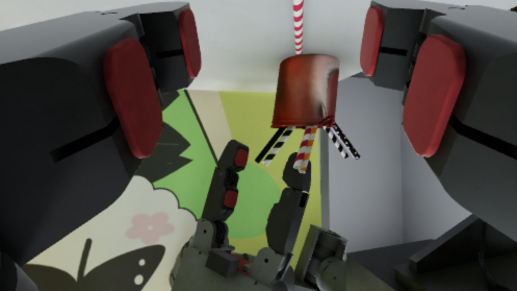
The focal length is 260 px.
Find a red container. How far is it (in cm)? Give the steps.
Position in the image: (316, 102)
Edge pixels: (276, 89), (336, 93)
Size in the image = sqrt((336 - 276)**2 + (93 - 89)**2) = 60 px
Actual size ~ 9.0 cm
Distance from the camera = focal length * actual size / size in the image = 260 * 9.0 / 60 = 39.0 cm
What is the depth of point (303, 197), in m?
0.400
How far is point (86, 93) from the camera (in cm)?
5.8
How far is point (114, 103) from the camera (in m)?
0.067
